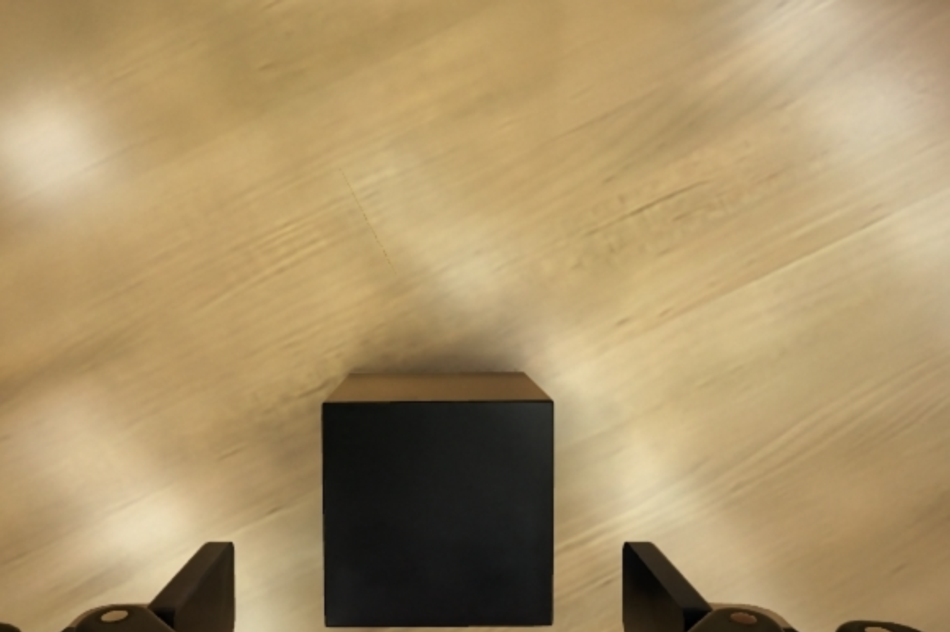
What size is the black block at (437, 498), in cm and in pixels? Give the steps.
Actual span ~ 8.1 cm
Edges: (437, 373), (437, 627)
Apparent span = 627 - 373 = 254 px
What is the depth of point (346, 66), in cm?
27.1
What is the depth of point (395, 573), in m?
0.21
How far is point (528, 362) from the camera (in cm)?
27.7
